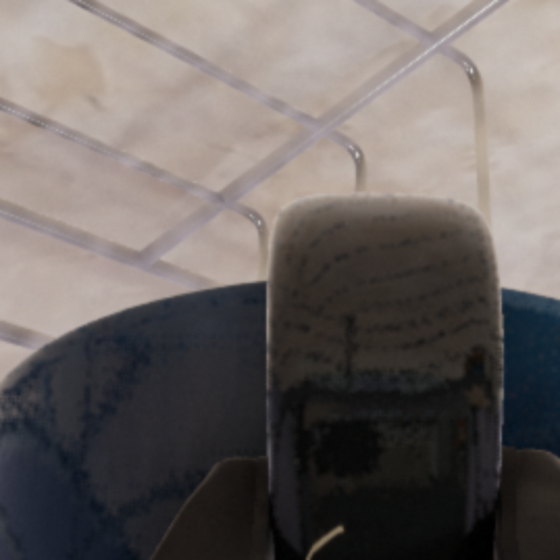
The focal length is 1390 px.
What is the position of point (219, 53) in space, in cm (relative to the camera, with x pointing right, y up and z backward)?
(-1.2, 4.6, -28.7)

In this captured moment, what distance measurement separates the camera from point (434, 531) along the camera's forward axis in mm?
81

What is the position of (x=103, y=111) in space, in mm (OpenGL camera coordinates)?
(-38, 36, -301)

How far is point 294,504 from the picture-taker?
0.269 ft

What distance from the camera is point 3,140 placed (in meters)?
0.31

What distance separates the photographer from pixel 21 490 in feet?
0.44

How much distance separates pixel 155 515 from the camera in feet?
0.39

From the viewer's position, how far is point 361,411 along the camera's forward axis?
0.08 meters

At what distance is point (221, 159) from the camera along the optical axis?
1.041ft

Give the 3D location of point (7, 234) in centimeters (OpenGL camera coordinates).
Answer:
(-6.5, 1.1, -33.9)

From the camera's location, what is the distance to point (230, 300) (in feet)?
0.42

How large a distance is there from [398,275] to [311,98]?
215mm

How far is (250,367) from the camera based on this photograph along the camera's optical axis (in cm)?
12.4
